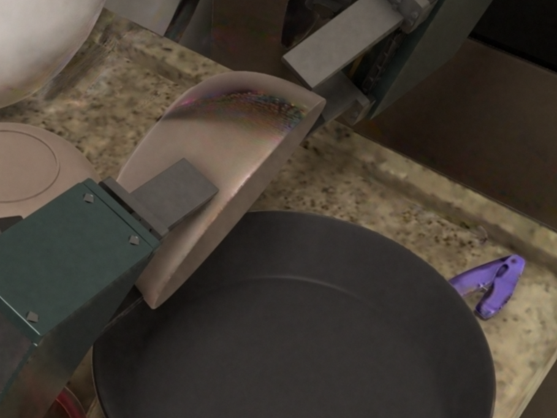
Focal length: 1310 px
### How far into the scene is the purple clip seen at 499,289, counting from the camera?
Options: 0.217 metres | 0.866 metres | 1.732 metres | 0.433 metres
0.866 metres

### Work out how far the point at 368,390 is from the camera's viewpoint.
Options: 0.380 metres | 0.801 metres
0.801 metres

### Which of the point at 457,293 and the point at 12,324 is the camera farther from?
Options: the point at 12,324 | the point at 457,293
the point at 457,293

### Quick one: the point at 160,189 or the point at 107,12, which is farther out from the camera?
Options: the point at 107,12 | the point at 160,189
the point at 107,12

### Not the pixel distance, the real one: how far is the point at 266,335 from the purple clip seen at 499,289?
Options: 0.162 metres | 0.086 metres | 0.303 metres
0.162 metres

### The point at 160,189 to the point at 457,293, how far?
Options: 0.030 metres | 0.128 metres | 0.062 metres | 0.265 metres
0.265 metres

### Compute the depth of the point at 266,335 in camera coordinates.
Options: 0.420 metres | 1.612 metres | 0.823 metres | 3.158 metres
0.823 metres

